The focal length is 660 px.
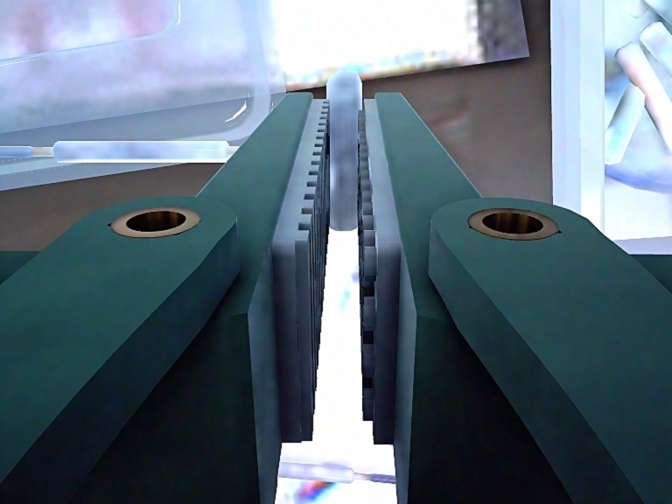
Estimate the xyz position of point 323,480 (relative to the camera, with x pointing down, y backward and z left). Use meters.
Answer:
(0.059, -0.169, 0.003)

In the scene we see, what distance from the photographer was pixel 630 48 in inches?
5.28

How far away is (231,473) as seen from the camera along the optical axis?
47 mm

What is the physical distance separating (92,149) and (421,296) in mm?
98

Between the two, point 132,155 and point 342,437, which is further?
point 342,437

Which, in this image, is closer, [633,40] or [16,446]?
[16,446]

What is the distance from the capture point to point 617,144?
13.5 cm

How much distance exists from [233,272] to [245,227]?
1.2 centimetres

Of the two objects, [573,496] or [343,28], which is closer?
[573,496]

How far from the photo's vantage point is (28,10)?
0.504 ft

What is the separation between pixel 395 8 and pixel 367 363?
0.370 feet

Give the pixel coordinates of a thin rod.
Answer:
(343, 476)

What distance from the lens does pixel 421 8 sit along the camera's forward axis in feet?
0.499

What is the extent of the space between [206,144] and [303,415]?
0.073 m

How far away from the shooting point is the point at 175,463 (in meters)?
0.047

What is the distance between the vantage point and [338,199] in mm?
122

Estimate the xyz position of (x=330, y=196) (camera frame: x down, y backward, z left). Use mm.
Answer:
(-10, -122, 1)

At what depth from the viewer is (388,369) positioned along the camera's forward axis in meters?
0.060
